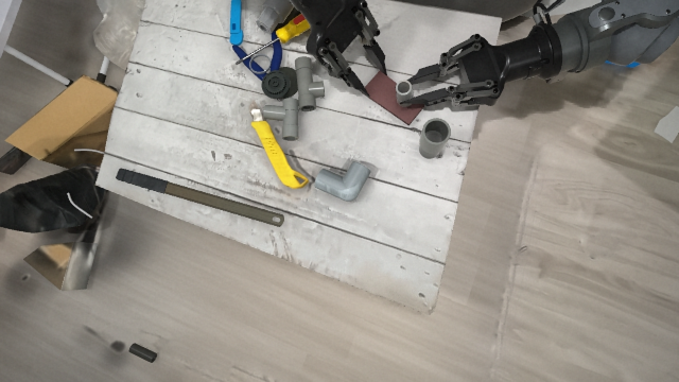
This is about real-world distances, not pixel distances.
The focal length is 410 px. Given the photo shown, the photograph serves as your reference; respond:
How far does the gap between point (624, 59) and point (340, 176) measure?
38.7cm

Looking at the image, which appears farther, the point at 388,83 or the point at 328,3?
the point at 388,83

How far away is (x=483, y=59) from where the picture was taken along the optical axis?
1.748 ft

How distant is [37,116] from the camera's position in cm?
75.1

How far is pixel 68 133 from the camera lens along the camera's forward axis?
28.96 inches

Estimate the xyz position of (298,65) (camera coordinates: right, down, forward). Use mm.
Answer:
(-58, -180, 592)

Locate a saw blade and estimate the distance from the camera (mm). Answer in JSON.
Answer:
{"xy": [248, 210], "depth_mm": 584}

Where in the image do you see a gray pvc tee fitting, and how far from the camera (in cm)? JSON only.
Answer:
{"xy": [301, 69], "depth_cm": 59.0}

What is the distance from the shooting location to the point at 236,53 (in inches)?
24.63

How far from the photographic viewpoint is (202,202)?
1.946 feet

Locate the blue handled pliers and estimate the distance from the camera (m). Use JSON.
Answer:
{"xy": [275, 59], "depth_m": 0.608}

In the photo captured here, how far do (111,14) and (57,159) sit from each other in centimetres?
33.8

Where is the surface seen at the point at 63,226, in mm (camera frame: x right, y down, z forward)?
(-500, 64, 749)

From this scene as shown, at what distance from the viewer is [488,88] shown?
523 millimetres

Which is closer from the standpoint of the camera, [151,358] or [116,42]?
[151,358]

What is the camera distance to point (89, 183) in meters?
0.783

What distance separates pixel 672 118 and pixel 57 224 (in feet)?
3.714

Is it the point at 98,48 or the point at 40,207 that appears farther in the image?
the point at 98,48

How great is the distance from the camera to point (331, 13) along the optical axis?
48.2 cm

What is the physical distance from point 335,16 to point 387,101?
144 millimetres

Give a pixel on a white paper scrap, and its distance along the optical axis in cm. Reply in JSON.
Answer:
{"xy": [664, 128], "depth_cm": 75.9}
